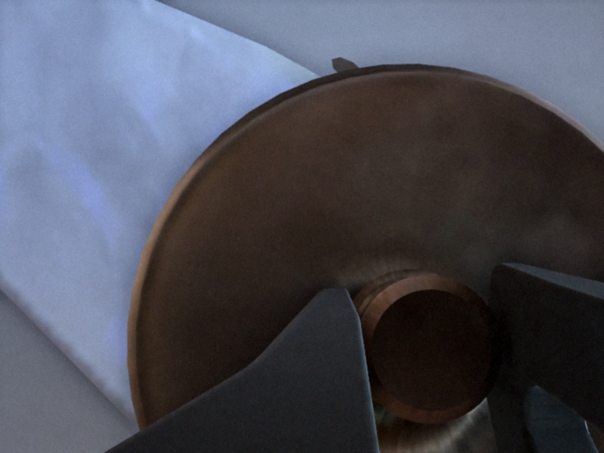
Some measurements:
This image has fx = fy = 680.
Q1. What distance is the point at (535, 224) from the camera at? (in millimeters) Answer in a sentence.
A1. The camera depth at the point at (535, 224) is 83 millimeters.

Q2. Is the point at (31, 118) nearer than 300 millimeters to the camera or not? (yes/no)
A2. yes

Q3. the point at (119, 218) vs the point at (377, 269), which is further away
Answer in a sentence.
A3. Given the point at (119, 218) and the point at (377, 269), the farther one from the lens is the point at (119, 218).

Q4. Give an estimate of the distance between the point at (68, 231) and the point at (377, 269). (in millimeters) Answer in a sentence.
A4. The 3D distance between the point at (68, 231) and the point at (377, 269) comes to 57 millimeters.

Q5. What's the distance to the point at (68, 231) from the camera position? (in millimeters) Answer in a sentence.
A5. The camera is separated from the point at (68, 231) by 113 millimeters.

